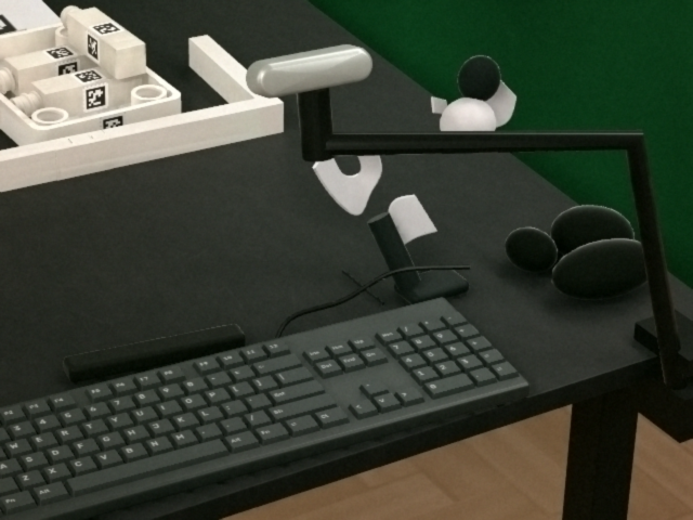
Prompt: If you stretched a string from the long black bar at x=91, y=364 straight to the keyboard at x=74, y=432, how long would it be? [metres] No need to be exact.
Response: 0.1 m

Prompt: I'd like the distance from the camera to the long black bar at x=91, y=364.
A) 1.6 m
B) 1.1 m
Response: A

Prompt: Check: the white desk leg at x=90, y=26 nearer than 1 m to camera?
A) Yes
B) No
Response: B

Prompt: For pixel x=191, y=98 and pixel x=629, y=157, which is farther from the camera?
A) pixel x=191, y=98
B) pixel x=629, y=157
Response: A

